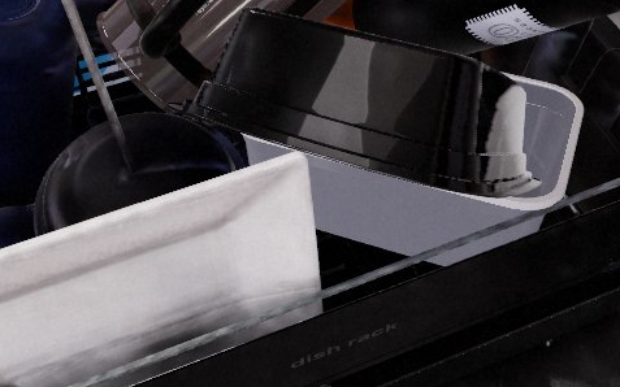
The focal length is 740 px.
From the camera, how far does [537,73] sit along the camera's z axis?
0.473 meters

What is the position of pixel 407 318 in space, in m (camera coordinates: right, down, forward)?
(0.050, 0.064, 0.379)

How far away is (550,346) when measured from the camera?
0.491m

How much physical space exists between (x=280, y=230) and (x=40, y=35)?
0.189 metres

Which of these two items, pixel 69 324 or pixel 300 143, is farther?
pixel 69 324

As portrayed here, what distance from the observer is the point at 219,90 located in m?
0.306

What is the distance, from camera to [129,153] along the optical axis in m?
0.338

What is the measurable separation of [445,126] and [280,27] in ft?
0.262

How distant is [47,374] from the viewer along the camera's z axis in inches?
13.22

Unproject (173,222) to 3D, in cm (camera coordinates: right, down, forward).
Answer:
(-5.1, 1.1, 28.1)

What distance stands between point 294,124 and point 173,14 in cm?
12.2

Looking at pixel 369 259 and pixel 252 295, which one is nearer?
pixel 252 295

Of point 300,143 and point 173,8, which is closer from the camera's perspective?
point 300,143

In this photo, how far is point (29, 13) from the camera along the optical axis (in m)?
0.404

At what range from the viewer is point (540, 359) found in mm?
486

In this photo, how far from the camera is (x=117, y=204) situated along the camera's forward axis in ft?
1.123

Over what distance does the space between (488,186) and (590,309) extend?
0.778 feet
